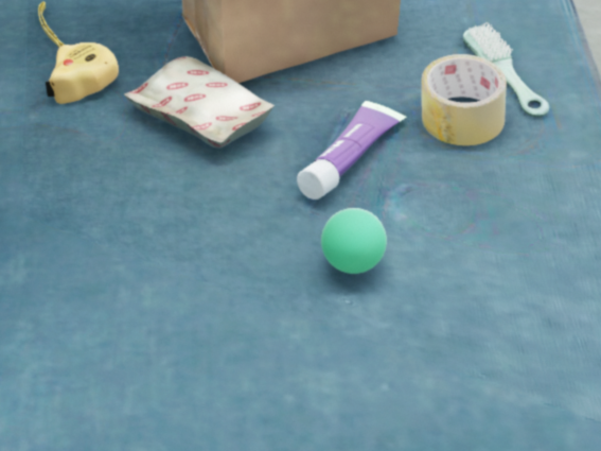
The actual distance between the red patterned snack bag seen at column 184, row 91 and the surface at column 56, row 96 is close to 0.15 metres.
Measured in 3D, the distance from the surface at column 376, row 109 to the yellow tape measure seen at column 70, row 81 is 0.34 metres.
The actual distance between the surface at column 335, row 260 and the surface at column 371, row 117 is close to 0.24 metres.
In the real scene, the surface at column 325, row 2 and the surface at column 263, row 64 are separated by 0.10 metres, point to point.
